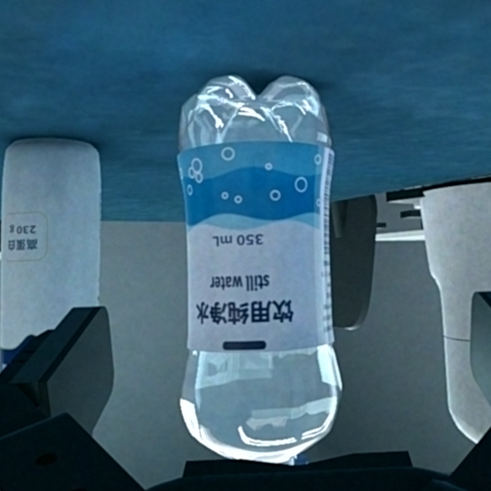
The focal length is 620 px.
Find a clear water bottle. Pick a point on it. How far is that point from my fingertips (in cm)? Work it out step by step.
Where the fingertips would meet: at (292, 326), depth: about 15.2 cm
Clear water bottle: at (255, 181), depth: about 21.9 cm
Forward = object depth - fingertip depth = 21.9 - 15.2 = 6.7 cm
Right of the fingertips: about -1.5 cm
Down from the fingertips: about -3.6 cm
Distance = sqrt(forward^2 + right^2 + down^2) = sqrt(6.7^2 + (-1.5)^2 + (-3.6)^2) = 7.8 cm
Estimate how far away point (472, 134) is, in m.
0.353
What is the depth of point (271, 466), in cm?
8.4
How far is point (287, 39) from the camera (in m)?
0.197
